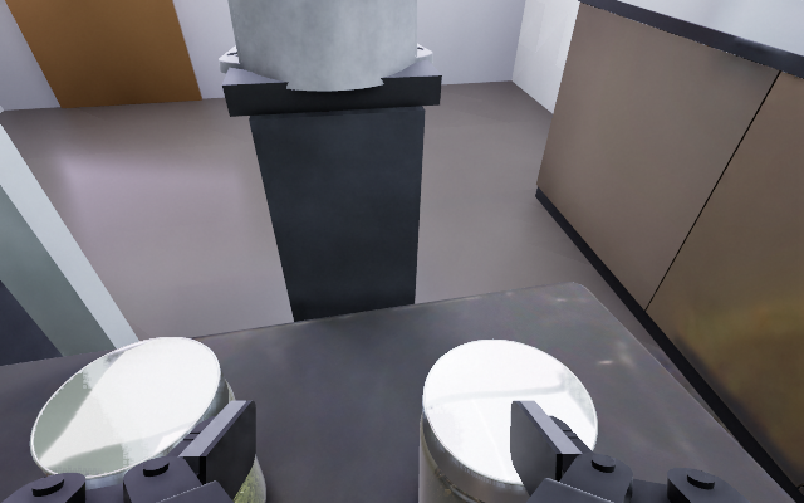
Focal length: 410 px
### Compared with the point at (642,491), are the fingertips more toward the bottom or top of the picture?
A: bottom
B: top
B

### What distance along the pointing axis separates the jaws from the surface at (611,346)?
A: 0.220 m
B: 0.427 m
A

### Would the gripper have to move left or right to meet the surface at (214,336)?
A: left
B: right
A

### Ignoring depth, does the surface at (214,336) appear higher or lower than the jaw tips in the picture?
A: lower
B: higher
B

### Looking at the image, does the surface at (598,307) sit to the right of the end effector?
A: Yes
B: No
A

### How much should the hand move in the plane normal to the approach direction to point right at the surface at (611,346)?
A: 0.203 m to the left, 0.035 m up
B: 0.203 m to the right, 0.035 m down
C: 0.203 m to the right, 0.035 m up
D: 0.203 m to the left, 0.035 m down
B

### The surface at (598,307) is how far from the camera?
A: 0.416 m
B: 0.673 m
A

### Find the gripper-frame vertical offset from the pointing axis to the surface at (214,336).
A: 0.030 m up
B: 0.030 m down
B

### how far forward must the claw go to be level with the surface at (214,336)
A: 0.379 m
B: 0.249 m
B

